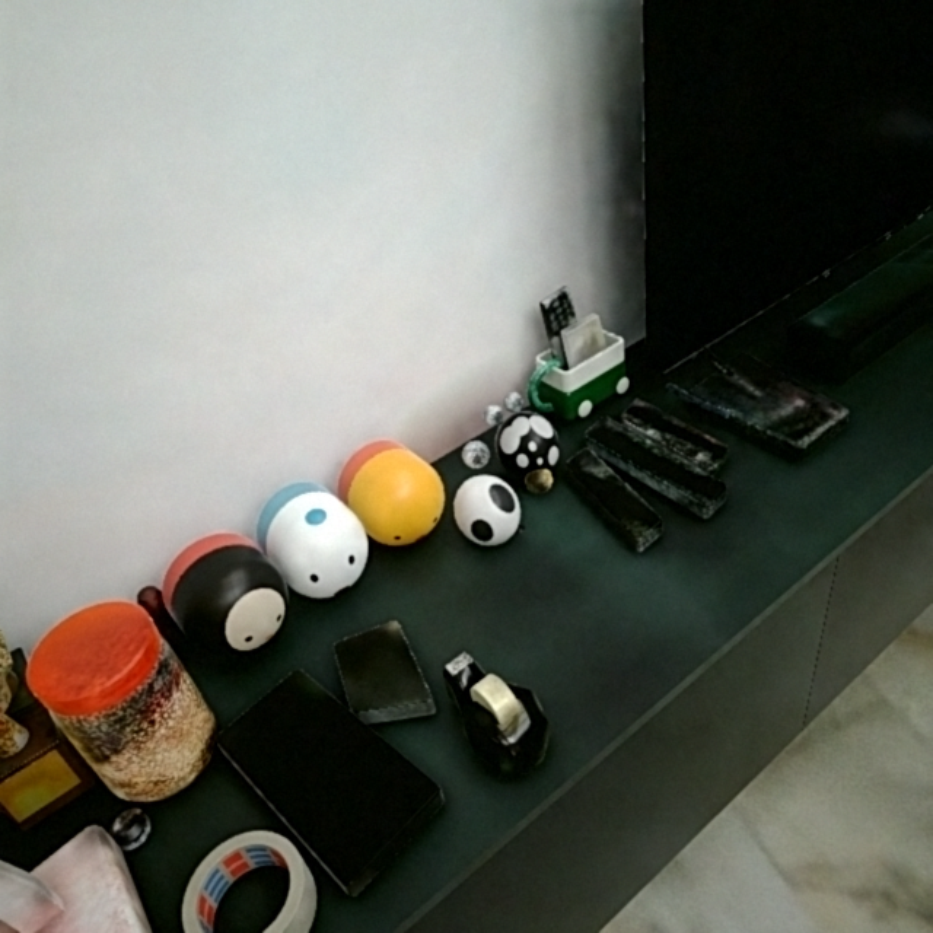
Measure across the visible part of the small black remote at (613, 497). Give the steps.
Physical span: about 4.4 cm
Opposite edges: (599, 511), (627, 485)
Span in pixels = sqrt((627 - 599)^2 + (511 - 485)^2) = 38 px
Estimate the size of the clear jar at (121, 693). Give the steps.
Physical span: about 18.1 cm
Opposite edges: (65, 619), (189, 784)
Span in pixels = sqrt((189 - 65)^2 + (784 - 619)^2) = 206 px
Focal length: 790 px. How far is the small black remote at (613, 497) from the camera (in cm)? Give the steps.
Distance from the camera = focal length * physical span / span in pixels = 790 * 4.4 / 38 = 91.5 cm
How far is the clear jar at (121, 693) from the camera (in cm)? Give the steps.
Distance from the camera = focal length * physical span / span in pixels = 790 * 18.1 / 206 = 69.4 cm
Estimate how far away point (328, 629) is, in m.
0.826
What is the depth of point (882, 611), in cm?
101.3
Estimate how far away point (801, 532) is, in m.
0.831
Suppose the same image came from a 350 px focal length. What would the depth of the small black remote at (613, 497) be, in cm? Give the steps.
Distance from the camera = focal length * physical span / span in pixels = 350 * 4.4 / 38 = 40.5 cm
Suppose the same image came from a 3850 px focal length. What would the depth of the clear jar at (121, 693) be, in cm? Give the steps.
Distance from the camera = focal length * physical span / span in pixels = 3850 * 18.1 / 206 = 338.3 cm
